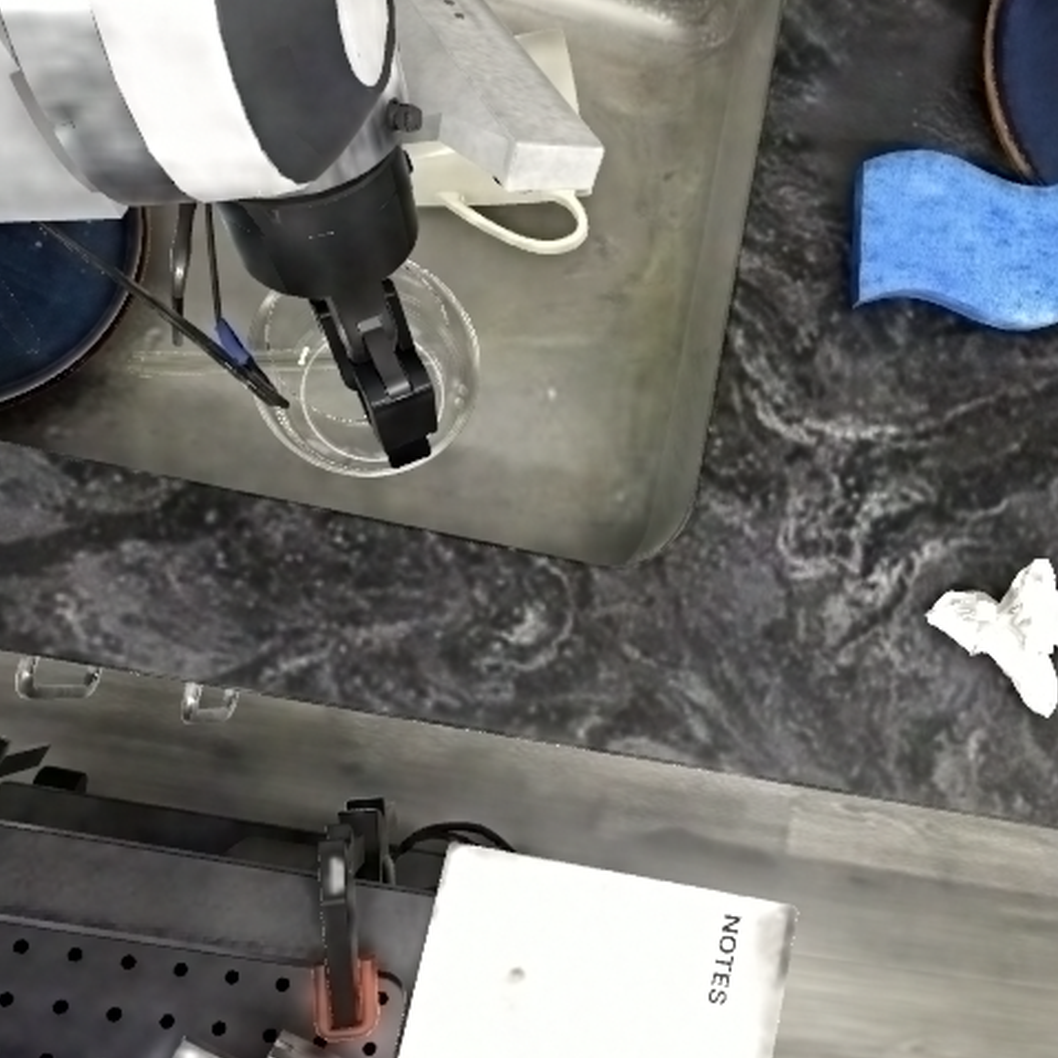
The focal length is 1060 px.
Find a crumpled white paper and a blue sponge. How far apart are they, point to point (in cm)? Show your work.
Crumpled white paper: at (1048, 615), depth ~ 50.8 cm
Blue sponge: at (959, 208), depth ~ 52.4 cm
Offset across the image ~ 20.4 cm
Depth offset = 52.4 - 50.8 = 1.6 cm
Straight-line distance = sqrt(offset across the image**2 + depth offset**2) = sqrt(20.4**2 + 1.6**2) = 20.5 cm
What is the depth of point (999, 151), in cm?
57.7
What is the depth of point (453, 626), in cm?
48.5
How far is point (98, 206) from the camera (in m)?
0.273
